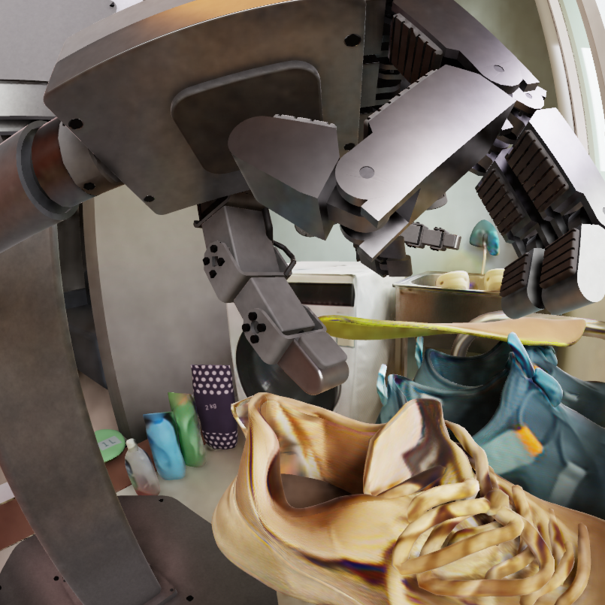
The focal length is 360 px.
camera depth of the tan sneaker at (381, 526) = 0.10 meters.
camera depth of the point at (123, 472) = 1.40 meters.
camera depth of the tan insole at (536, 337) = 0.24 meters.
